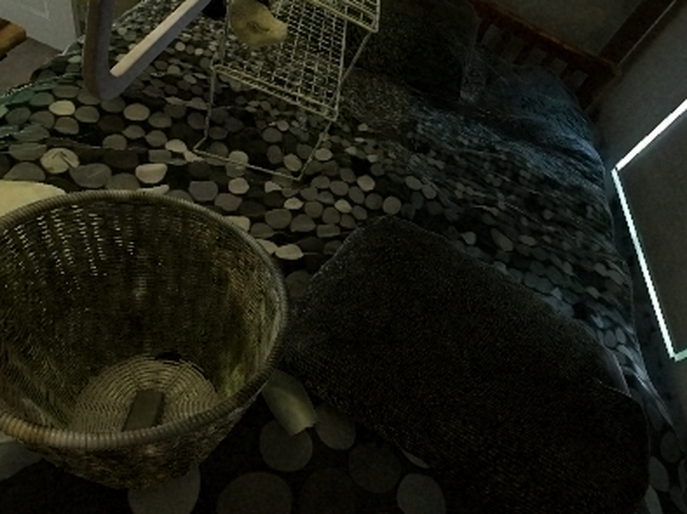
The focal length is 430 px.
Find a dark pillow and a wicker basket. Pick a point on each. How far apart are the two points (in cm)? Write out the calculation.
Dark pillow: pixel (368, 309), depth ≈ 66.0 cm
Wicker basket: pixel (9, 328), depth ≈ 42.9 cm
Difference in the image plane ≈ 36.2 cm
Depth difference = 66.0 - 42.9 = 23.1 cm
Distance = √(difference in the image plane² + depth difference²) = √(36.2² + 23.1²) = 42.9 cm
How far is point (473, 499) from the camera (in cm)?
64.2
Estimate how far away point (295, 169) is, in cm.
98.7
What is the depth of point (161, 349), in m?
0.63
